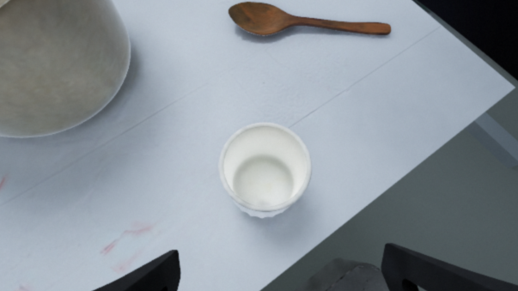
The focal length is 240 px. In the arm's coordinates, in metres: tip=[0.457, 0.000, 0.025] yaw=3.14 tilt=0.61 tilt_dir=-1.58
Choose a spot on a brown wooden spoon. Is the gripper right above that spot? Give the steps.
Brown wooden spoon: pixel (251, 21)
Where the gripper would land: (268, 249)
Gap right in the picture ≈ -0.017 m
Gap up in the picture ≈ 0.251 m
Picture right, in the arm's axes = (cos(yaw), sin(yaw)) = (cos(3.14), sin(3.14)) = (-1.000, 0.002)
Picture up, in the arm's axes = (-sin(yaw), cos(yaw)) = (-0.002, -1.000)
Move = gap right × picture right + gap up × picture up = -0.017 × (-1.000, 0.002) + 0.251 × (-0.002, -1.000) = (0.016, -0.251) m
Target = tip + move = (0.457, 0.000) + (0.016, -0.251) = (0.473, -0.251) m
Length of the move = √(0.016² + (-0.251)²) = 0.252 m
Lined up (within 0.02 m)? 0.252 ≥ 0.02, so no
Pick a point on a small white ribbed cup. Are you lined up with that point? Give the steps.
Small white ribbed cup: pixel (283, 168)
Where the gripper would land: (268, 249)
Gap right in the picture ≈ 0.015 m
Gap up in the picture ≈ 0.072 m
Picture right, in the arm's axes = (cos(yaw), sin(yaw)) = (cos(3.14), sin(3.14)) = (-1.000, 0.002)
Picture up, in the arm's axes = (-sin(yaw), cos(yaw)) = (-0.002, -1.000)
Move = gap right × picture right + gap up × picture up = 0.015 × (-1.000, 0.002) + 0.072 × (-0.002, -1.000) = (-0.015, -0.072) m
Target = tip + move = (0.457, 0.000) + (-0.015, -0.072) = (0.442, -0.072) m
Length of the move = √((-0.015)² + (-0.072)²) = 0.074 m
Lined up (within 0.02 m)? 0.074 ≥ 0.02, so no
